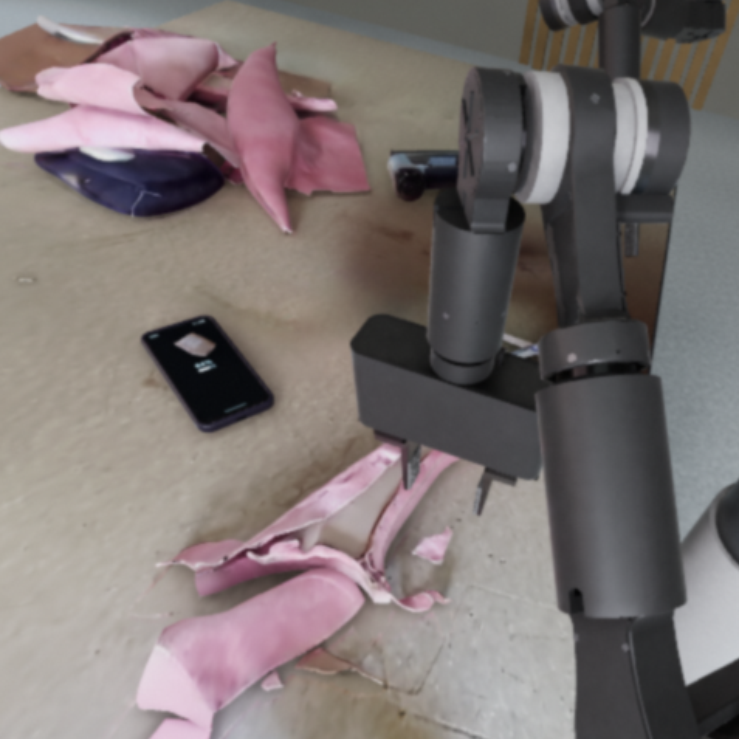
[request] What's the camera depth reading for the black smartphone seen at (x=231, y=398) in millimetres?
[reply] 669 millimetres
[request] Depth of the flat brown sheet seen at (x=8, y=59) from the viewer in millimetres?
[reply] 1272 millimetres
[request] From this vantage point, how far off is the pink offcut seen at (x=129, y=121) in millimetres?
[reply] 958 millimetres
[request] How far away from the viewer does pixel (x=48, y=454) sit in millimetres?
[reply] 634 millimetres
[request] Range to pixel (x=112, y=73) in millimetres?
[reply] 928 millimetres
